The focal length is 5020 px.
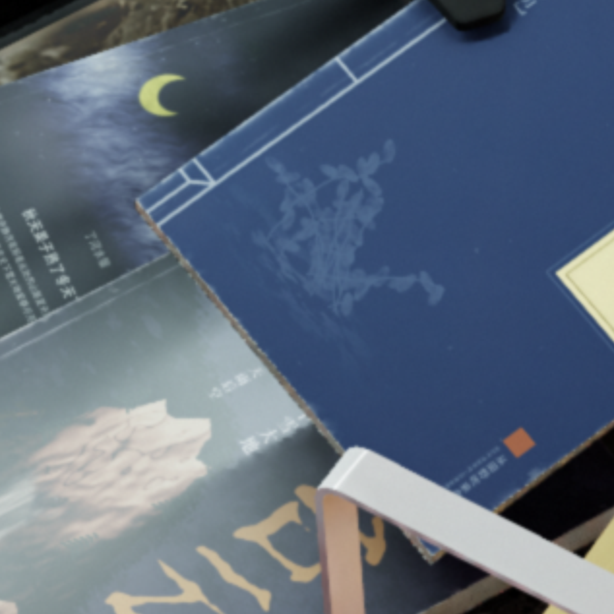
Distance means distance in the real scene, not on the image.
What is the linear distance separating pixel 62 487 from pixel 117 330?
0.056 metres

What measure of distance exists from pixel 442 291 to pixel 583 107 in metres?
0.068

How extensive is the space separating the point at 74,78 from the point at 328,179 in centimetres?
16.6

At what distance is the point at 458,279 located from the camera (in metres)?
1.366

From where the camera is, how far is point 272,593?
4.553 feet

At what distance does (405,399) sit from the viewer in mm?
1353

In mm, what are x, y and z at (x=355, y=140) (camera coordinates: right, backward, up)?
(13, -1380, 46)

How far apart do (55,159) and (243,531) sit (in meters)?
0.156

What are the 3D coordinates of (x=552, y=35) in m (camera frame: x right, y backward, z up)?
(0.068, -1.393, 0.075)

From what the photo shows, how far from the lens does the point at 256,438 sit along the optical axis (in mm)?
1419

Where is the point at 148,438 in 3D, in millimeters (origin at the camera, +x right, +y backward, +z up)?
(-45, -1419, -37)

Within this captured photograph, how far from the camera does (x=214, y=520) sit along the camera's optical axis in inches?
55.22

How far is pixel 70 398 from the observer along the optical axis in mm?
1428

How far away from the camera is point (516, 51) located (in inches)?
54.77

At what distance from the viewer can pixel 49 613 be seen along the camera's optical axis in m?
1.385

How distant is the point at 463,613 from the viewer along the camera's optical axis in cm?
139.8
